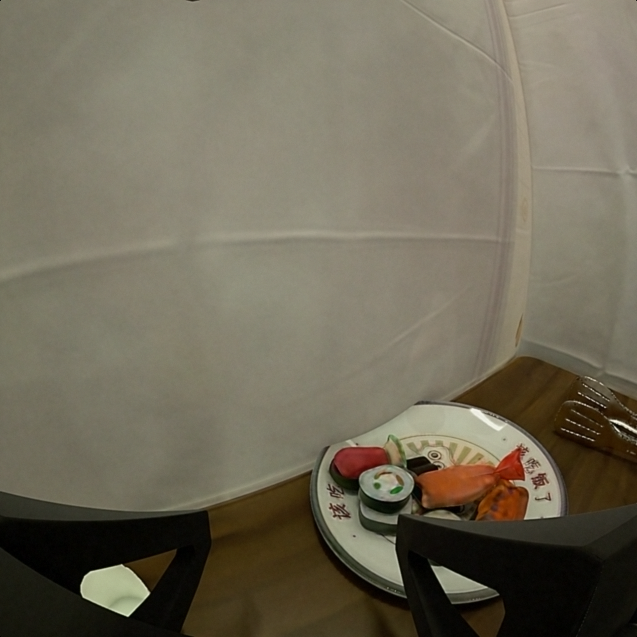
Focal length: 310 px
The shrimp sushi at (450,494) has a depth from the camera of 16 cm.
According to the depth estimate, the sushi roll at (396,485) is 17 cm from the camera.
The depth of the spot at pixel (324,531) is 15 cm.
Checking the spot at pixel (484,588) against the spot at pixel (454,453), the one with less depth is the spot at pixel (484,588).
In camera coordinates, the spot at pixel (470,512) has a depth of 16 cm.
